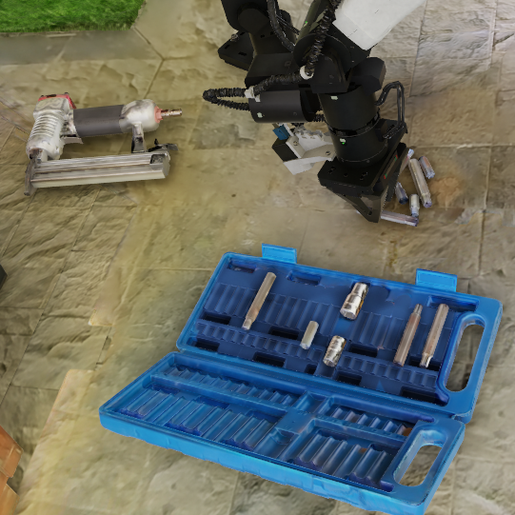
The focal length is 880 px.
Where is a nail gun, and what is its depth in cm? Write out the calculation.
Position in the image: (62, 115)
Endpoints: (26, 143), (178, 149)
Size in pixels = sqrt((178 - 26)^2 + (149 - 143)^2) = 152 px
Physical size ≈ 21.9 cm
Distance from the camera = focal length * physical size / size in pixels = 880 * 21.9 / 152 = 126.8 cm
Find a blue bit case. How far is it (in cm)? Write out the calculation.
Position in the image: (229, 390)
Endpoints: (186, 323), (472, 411)
Size in pixels = sqrt((472 - 186)^2 + (411 - 323)^2) = 299 px
Physical size ≈ 32.0 cm
Distance from the camera = focal length * physical size / size in pixels = 880 * 32.0 / 299 = 94.2 cm
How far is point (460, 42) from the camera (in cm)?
120.4
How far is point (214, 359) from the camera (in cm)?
92.3
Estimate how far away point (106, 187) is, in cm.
120.0
